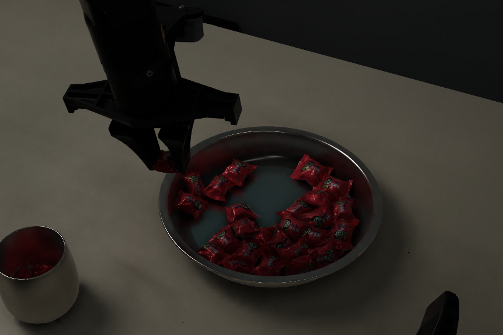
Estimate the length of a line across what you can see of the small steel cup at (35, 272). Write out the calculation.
Real size: about 9.1 cm
Opposite edges: (20, 228), (51, 320)
Size in pixels = sqrt((51 - 20)^2 + (320 - 228)^2) = 97 px
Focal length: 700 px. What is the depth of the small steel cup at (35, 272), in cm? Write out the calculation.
Distance = focal length * real size / size in pixels = 700 * 9.1 / 97 = 65.7 cm
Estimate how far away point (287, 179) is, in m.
0.799
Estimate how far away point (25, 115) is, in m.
0.911
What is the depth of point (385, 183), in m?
0.791
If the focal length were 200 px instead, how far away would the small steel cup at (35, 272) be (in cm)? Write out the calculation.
Distance = focal length * real size / size in pixels = 200 * 9.1 / 97 = 18.8 cm
